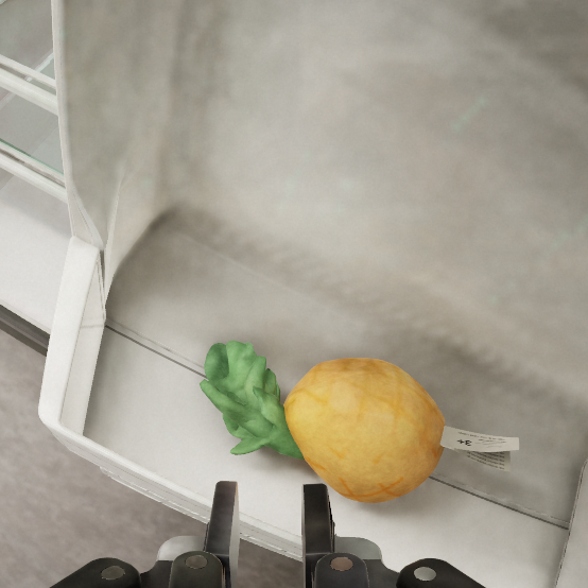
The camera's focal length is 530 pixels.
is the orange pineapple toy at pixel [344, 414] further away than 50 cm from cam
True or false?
False.
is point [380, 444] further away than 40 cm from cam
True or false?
False.
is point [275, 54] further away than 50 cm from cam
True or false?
False.
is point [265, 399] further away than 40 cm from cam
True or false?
False.
